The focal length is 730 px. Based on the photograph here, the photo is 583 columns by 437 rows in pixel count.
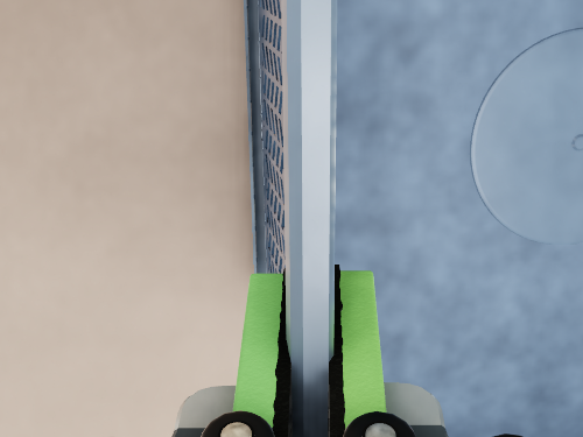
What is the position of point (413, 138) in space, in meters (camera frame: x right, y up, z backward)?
(0.042, 0.028, -0.249)

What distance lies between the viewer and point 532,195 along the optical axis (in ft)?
0.850

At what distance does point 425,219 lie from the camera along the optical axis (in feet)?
0.853

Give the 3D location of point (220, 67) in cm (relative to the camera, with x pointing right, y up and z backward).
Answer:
(-3.5, 7.6, -37.1)

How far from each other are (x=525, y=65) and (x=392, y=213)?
6.7 centimetres

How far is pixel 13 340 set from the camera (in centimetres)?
41.3

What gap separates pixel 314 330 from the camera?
5.03 inches

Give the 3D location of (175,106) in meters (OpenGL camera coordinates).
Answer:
(-0.059, 0.057, -0.376)

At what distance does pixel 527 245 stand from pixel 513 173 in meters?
0.030

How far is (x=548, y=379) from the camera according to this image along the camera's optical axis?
0.945 feet

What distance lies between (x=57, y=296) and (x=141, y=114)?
113 millimetres

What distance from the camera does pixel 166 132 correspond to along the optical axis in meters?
0.380

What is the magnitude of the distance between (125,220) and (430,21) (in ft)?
0.712

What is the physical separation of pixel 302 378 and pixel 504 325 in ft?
0.549

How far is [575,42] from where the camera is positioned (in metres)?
0.242

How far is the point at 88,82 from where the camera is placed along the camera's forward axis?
1.208ft

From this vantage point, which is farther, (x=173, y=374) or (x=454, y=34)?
(x=173, y=374)

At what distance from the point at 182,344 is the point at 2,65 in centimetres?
17.6

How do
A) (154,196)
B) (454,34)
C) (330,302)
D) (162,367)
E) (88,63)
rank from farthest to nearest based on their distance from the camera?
(162,367) → (154,196) → (88,63) → (454,34) → (330,302)

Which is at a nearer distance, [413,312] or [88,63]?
[413,312]

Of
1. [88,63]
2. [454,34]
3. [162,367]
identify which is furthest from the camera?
[162,367]

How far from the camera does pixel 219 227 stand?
1.312ft

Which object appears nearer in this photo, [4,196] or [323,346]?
[323,346]
